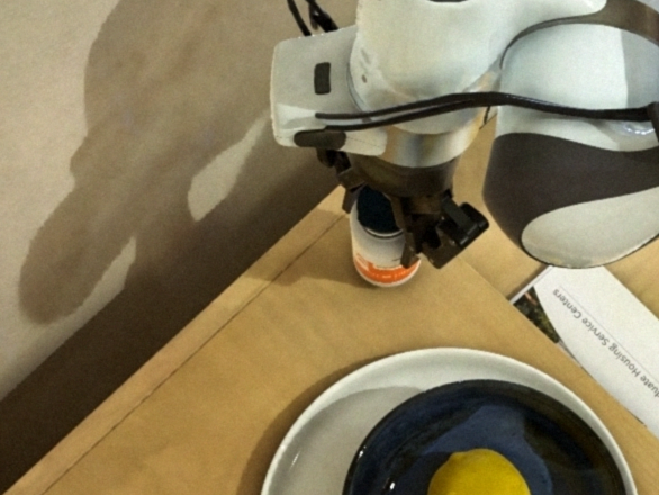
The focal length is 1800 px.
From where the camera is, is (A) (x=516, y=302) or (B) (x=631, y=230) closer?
(B) (x=631, y=230)

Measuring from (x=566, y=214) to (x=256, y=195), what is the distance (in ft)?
2.00

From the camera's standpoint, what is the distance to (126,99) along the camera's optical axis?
3.961 feet

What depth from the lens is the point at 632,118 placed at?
3.029 feet

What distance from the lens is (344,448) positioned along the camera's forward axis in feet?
4.14

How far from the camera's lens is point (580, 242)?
94.2 centimetres

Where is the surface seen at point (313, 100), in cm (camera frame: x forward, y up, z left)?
(106.0, 8.6, 1.0)

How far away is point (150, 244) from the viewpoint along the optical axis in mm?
1412

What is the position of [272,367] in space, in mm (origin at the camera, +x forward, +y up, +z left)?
(1296, -86, 41)

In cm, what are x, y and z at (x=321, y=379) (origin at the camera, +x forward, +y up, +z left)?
(129.1, -9.5, 0.6)

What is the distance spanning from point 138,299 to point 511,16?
0.60 metres

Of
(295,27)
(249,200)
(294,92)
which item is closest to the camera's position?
(294,92)

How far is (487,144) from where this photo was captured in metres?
1.39

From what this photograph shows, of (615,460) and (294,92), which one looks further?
(615,460)

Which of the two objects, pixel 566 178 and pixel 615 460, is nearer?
pixel 566 178

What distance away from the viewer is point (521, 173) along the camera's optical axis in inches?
36.71

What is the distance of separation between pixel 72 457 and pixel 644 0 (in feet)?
1.78

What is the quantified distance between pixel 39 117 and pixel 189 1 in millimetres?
126

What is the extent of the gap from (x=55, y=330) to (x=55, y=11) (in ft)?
1.28

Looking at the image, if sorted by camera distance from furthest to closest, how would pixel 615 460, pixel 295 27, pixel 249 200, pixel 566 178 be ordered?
pixel 249 200, pixel 295 27, pixel 615 460, pixel 566 178

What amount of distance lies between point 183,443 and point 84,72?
290 mm

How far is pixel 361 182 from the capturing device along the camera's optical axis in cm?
118.7

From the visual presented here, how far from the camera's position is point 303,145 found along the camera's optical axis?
1.07 meters
